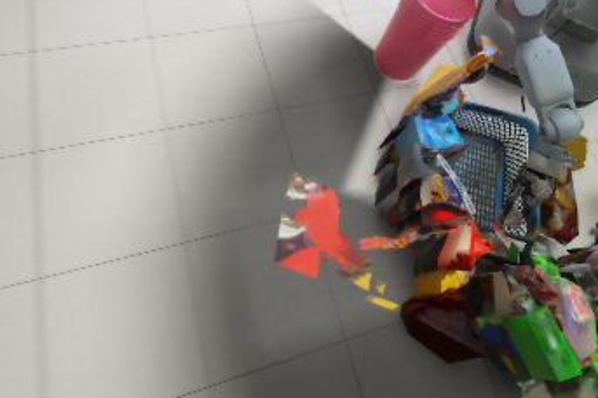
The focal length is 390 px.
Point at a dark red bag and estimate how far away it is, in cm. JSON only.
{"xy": [452, 316], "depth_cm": 112.0}
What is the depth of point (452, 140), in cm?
120.4
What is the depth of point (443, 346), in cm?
112.4
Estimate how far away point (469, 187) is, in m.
1.407
